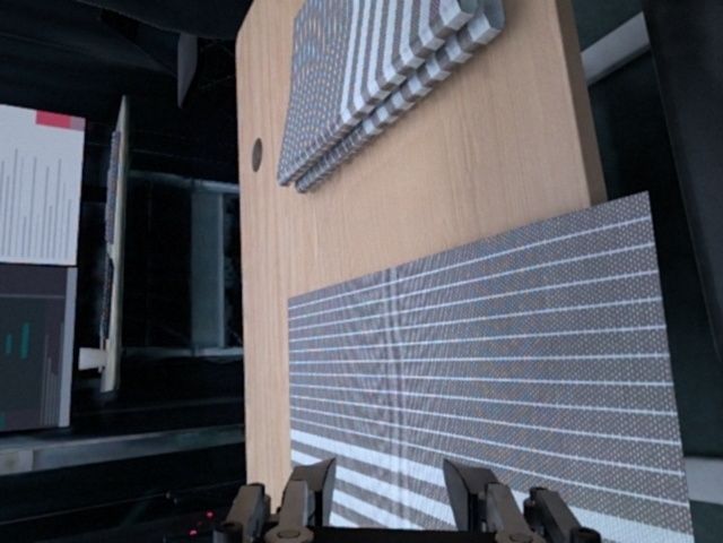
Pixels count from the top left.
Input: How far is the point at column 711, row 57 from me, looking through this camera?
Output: Around 0.563 meters
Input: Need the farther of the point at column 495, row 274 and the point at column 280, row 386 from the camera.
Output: The point at column 280, row 386
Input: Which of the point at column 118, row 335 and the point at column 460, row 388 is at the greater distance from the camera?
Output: The point at column 118, row 335
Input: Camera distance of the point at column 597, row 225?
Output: Around 0.265 meters
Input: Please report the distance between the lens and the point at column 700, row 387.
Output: Around 0.802 meters
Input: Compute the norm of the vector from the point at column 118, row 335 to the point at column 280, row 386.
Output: Around 1.275 meters
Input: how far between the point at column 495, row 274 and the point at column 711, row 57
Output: Around 0.445 meters
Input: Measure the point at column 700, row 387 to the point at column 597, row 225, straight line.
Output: Around 0.701 meters
